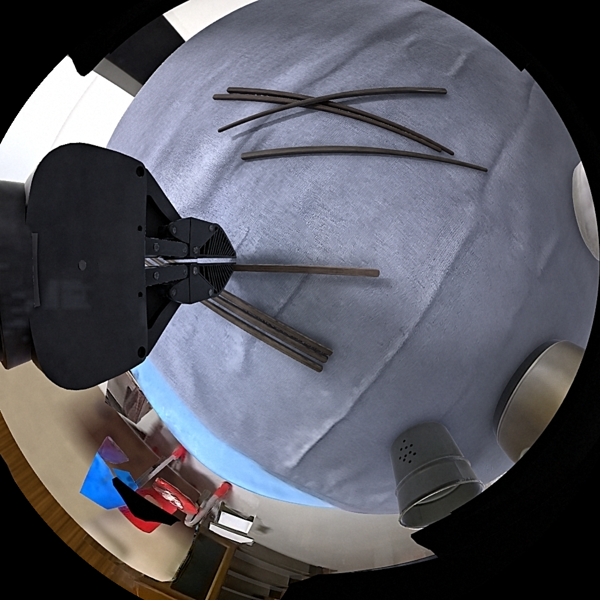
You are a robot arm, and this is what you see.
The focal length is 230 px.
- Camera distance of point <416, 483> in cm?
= 14.0
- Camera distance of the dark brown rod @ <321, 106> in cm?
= 16.9
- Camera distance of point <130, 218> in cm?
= 6.2
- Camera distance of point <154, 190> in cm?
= 9.1
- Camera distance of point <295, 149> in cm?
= 18.0
